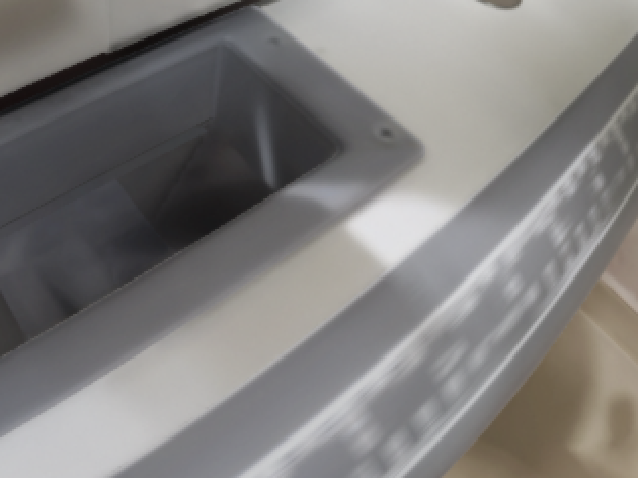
Question: For my depth test, please say which of the spot at pixel (x=185, y=207) and the grey scrap chute at (x=327, y=134) is the farther object.
Answer: the spot at pixel (x=185, y=207)

Question: Distance from the grey scrap chute at (x=327, y=134) to the spot at pixel (x=185, y=207)? (in cm) Roughly is fine. Spell it out.
Answer: ten centimetres

Question: the depth at the spot at pixel (x=140, y=29)? (in cm) Roughly is fine. Spell it out.
Answer: thirteen centimetres

Question: depth of the spot at pixel (x=408, y=140)
(in cm) Roughly is fine. Spell it out.
Answer: fourteen centimetres

